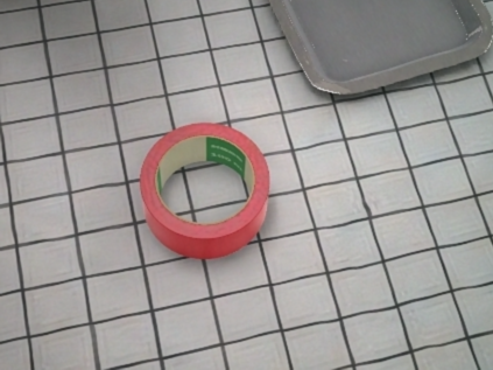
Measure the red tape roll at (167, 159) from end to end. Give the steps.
Actual size ≈ 11.0 cm
Edges: (204, 122), (204, 259)
Apparent size = 259 - 122 = 137 px
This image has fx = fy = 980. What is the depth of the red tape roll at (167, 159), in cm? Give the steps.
Depth = focal length * actual size / apparent size = 980 * 11.0 / 137 = 78.7 cm
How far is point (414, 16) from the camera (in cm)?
91.3
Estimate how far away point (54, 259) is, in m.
0.78
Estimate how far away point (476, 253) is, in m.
0.81
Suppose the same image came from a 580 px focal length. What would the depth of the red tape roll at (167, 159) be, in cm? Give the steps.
Depth = focal length * actual size / apparent size = 580 * 11.0 / 137 = 46.6 cm
